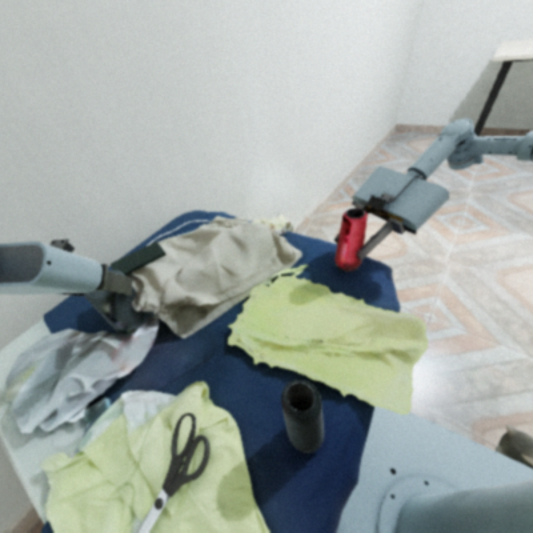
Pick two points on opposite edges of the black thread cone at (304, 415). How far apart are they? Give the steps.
Actual size ≈ 4.4 cm
Edge pixels: (285, 419), (322, 412)
Apparent size = √((322 - 285)² + (419 - 412)²) = 38 px
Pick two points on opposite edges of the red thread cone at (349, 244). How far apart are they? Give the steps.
Actual size ≈ 14.1 cm
Edge pixels: (346, 271), (355, 208)
Apparent size = √((355 - 346)² + (271 - 208)²) = 64 px
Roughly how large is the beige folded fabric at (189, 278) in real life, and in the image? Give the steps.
Actual size ≈ 33.4 cm
Edge pixels: (141, 310), (269, 226)
Apparent size = √((269 - 141)² + (310 - 226)²) = 153 px
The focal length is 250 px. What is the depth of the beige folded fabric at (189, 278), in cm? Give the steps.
Depth = focal length · actual size / apparent size = 250 · 33.4 / 153 = 54.6 cm
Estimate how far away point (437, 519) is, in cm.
39.9
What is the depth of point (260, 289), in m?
0.561
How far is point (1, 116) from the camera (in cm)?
51.9
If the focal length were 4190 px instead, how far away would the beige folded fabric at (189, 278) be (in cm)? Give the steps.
Depth = focal length · actual size / apparent size = 4190 · 33.4 / 153 = 914.7 cm
